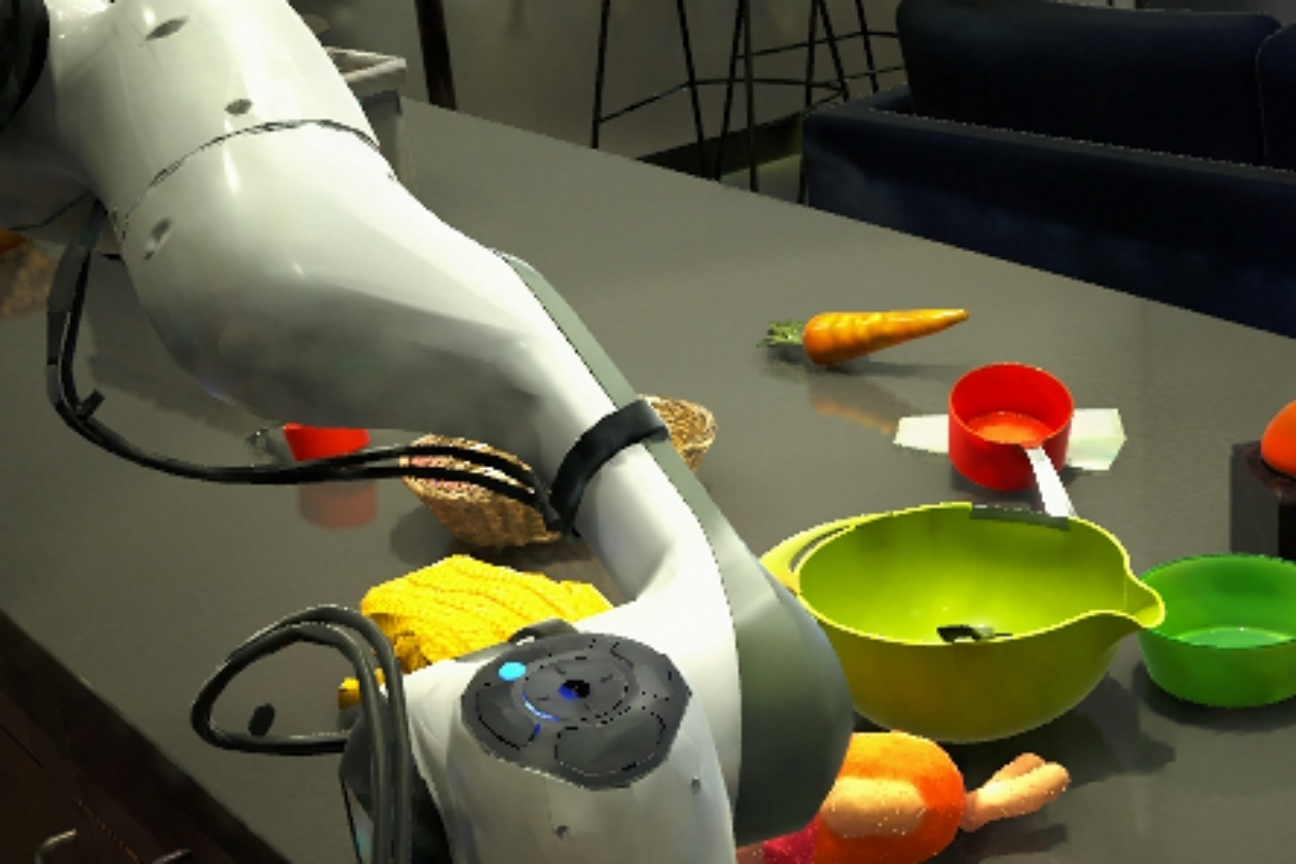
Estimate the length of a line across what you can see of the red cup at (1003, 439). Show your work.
True size ≈ 8.2 cm
Edges: (949, 439), (1067, 439)
Size in the image = 1067 − 949 = 118 px
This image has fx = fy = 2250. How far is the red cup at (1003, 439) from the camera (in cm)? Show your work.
Depth = focal length × true size ÷ size in the image = 2250 × 8.2 ÷ 118 = 156.4 cm
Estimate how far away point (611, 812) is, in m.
0.665
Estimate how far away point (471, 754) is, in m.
0.679
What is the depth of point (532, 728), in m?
0.673
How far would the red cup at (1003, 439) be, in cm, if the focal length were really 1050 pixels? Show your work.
Depth = focal length × true size ÷ size in the image = 1050 × 8.2 ÷ 118 = 73.0 cm
